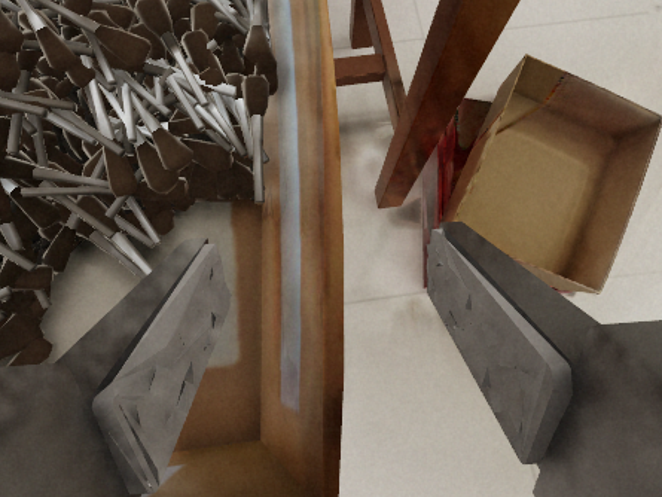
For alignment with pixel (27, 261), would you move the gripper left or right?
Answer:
Left
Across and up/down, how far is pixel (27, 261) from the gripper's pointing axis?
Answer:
Left by 8.7 centimetres, then down by 1.2 centimetres
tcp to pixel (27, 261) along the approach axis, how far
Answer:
3.1 centimetres
